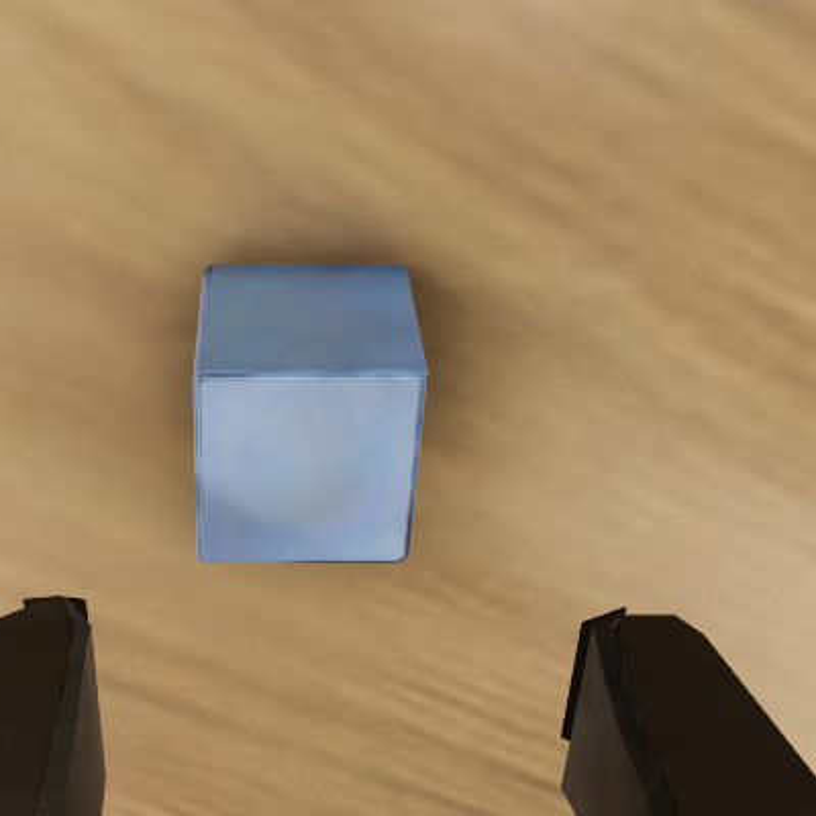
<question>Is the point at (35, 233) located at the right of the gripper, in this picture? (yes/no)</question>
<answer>no</answer>
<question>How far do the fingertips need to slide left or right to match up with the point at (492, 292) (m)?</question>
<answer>That's 0.024 m right.</answer>
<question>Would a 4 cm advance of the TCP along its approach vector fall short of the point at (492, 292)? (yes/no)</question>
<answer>yes</answer>
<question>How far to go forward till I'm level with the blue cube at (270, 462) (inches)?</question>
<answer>I'd say 1.1 in.</answer>
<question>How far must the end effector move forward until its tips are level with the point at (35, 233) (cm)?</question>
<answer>5.8 cm forward.</answer>
